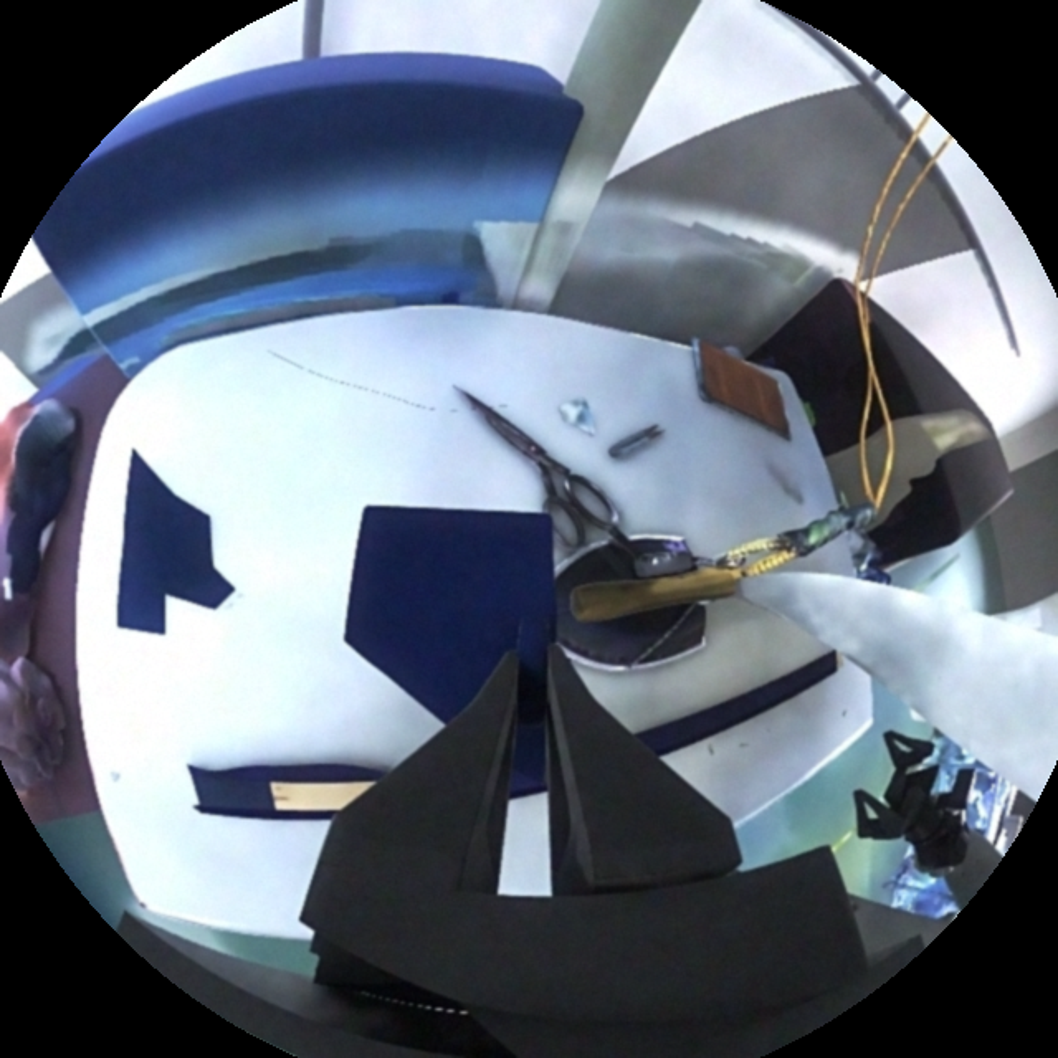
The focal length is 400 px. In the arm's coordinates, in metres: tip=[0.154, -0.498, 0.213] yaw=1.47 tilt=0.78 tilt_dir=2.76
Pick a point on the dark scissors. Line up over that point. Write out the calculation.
Dark scissors: at (521, 438)
Where the gripper would land: (455, 649)
Offset right in the picture ≈ 0.060 m
Offset up in the picture ≈ 0.251 m
Picture right, in the arm's axes = (cos(yaw), sin(yaw)) = (cos(1.47), sin(1.47)) = (0.101, 0.995)
Picture up, in the arm's axes = (-sin(yaw), cos(yaw)) = (-0.995, 0.101)
Move = offset right × picture right + offset up × picture up = 0.060 × (0.101, 0.995) + 0.251 × (-0.995, 0.101) = (-0.244, 0.085) m
New position = tip + move = (0.154, -0.498) + (-0.244, 0.085) = (-0.090, -0.413) m
Length of the move = √((-0.244)² + 0.085²) = 0.258 m
Lined up before the move (within 0.02 m)? 0.258 ≥ 0.02, so no
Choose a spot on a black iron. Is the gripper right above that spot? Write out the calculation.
Black iron: at (633, 584)
Where the gripper would land: (455, 649)
Offset right in the picture ≈ 0.142 m
Offset up in the picture ≈ 0.061 m
Picture right, in the arm's axes = (cos(yaw), sin(yaw)) = (cos(1.47), sin(1.47)) = (0.101, 0.995)
Picture up, in the arm's axes = (-sin(yaw), cos(yaw)) = (-0.995, 0.101)
Move = offset right × picture right + offset up × picture up = 0.142 × (0.101, 0.995) + 0.061 × (-0.995, 0.101) = (-0.046, 0.147) m
New position = tip + move = (0.154, -0.498) + (-0.046, 0.147) = (0.108, -0.351) m
Length of the move = √((-0.046)² + 0.147²) = 0.154 m
Lined up (within 0.02 m)? 0.154 ≥ 0.02, so no
